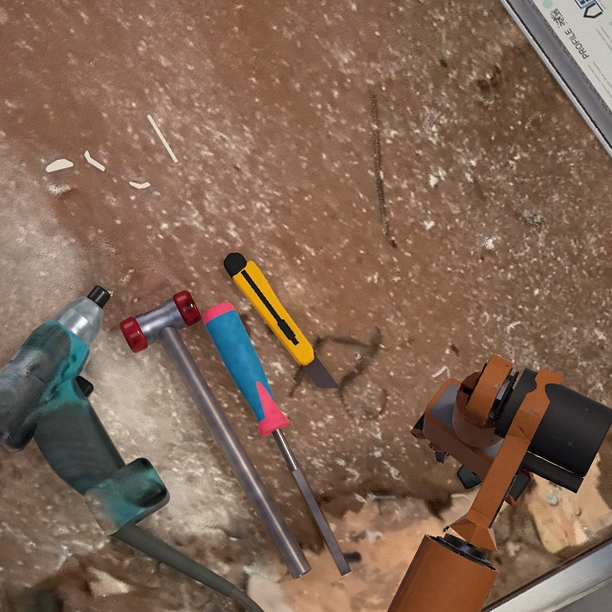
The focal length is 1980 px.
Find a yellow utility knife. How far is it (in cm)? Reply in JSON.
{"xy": [280, 320], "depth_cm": 180.6}
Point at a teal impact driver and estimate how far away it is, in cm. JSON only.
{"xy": [21, 406], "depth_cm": 176.3}
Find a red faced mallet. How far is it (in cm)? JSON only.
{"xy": [136, 333], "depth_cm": 179.6}
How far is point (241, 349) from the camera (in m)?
1.78
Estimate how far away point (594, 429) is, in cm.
139.0
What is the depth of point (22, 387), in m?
1.76
